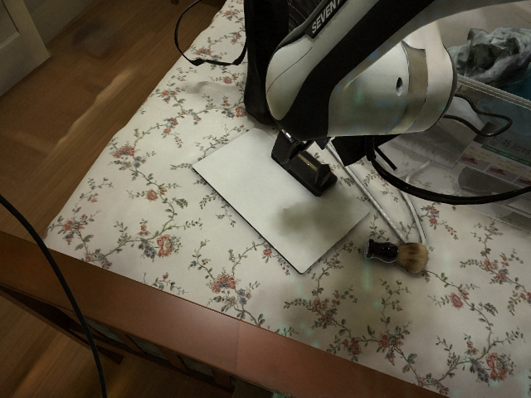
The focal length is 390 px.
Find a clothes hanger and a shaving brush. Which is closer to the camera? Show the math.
Clothes hanger: pixel (347, 168), depth ≈ 79.3 cm
Shaving brush: pixel (401, 254), depth ≈ 66.5 cm
Comparison: 66.5 < 79.3
Answer: shaving brush
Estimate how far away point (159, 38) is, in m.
2.195
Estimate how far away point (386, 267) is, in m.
0.681
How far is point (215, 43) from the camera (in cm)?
97.3
